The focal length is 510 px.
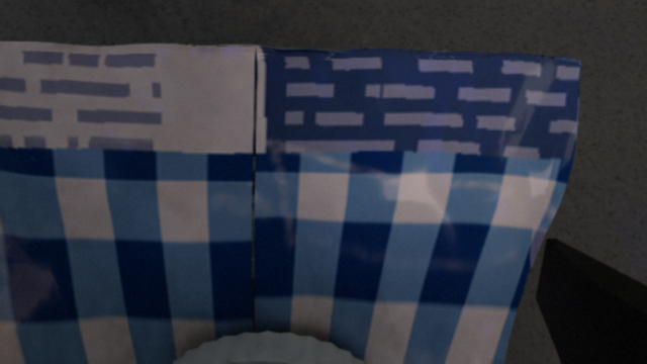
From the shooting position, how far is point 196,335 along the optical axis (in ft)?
0.195

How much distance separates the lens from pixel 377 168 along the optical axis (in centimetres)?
5.5

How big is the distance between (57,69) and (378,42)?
0.249m

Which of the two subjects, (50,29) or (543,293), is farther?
(50,29)

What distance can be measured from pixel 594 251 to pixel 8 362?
0.852 feet

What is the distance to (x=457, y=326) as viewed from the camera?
2.28 inches

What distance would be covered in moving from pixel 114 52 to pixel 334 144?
0.025 metres

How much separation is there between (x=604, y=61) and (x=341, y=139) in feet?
0.933

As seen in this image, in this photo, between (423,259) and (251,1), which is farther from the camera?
(251,1)

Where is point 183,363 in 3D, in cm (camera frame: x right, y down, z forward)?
(-1.6, 2.0, 5.7)

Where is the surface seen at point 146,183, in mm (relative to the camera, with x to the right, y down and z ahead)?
(-19, 0, 55)

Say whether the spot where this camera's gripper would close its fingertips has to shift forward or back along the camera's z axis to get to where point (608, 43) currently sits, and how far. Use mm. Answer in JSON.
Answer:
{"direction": "forward", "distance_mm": 207}

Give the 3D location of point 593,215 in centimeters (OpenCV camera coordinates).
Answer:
(13.7, 1.7, 25.8)

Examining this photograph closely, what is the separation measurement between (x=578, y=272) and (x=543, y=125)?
0.025m

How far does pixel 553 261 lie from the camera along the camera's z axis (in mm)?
77

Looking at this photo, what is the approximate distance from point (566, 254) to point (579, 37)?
0.259 m

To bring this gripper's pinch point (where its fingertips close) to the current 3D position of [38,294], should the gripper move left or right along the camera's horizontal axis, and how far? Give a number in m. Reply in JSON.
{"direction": "left", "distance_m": 0.025}

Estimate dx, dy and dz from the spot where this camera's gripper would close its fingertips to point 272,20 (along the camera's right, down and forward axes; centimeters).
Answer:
(-2.2, -10.8, 20.8)

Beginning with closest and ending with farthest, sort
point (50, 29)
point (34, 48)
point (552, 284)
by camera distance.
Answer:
point (34, 48) → point (552, 284) → point (50, 29)

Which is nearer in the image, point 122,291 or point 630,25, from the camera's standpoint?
point 122,291

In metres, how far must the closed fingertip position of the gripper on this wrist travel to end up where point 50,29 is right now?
0.271

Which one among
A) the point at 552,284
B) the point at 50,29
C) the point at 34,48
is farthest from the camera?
the point at 50,29

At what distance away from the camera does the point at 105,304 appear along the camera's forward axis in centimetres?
5.9

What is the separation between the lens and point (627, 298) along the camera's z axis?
61mm

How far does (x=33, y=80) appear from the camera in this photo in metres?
0.054

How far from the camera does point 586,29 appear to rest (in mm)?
291

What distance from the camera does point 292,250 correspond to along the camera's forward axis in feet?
0.192
